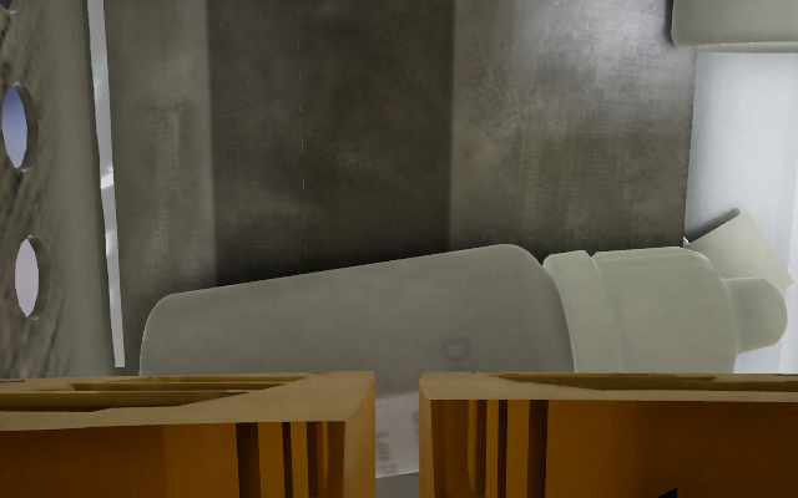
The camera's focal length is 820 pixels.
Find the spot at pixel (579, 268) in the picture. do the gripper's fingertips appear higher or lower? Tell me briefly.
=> In the picture, the gripper's fingertips appear lower than the spot at pixel (579, 268).
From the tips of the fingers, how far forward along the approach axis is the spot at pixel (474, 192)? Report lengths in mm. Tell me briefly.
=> Roughly 27 mm ahead of the tips.
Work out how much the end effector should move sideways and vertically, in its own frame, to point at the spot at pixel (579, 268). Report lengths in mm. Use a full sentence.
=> It's 19 mm right and 12 mm up in the gripper's frame.
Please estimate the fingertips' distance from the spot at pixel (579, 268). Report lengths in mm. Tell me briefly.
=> The spot at pixel (579, 268) is 25 mm away.
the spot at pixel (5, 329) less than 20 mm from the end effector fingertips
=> No
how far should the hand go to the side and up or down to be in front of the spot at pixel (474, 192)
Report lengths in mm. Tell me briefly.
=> Translate 9 mm right and 17 mm up.
